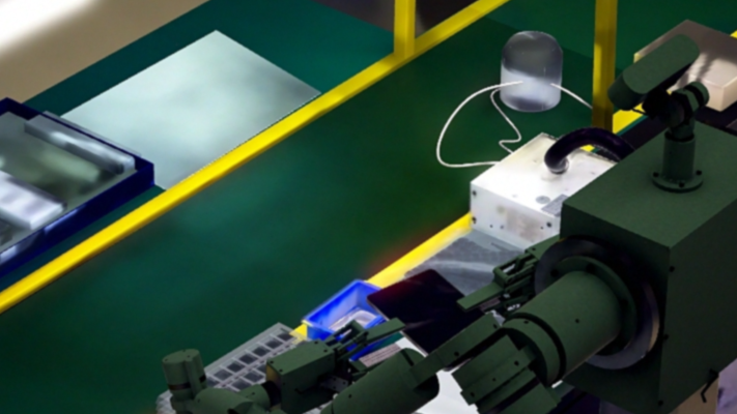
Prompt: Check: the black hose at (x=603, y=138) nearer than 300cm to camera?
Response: no

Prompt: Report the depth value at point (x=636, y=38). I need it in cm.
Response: roughly 563cm

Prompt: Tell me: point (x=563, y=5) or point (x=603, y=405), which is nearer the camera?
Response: point (x=603, y=405)

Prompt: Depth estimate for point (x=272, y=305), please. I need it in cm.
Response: roughly 486cm

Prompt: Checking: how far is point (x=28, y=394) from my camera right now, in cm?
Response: roughly 465cm

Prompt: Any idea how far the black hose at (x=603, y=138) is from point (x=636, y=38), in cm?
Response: roughly 81cm

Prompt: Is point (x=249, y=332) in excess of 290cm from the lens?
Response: yes

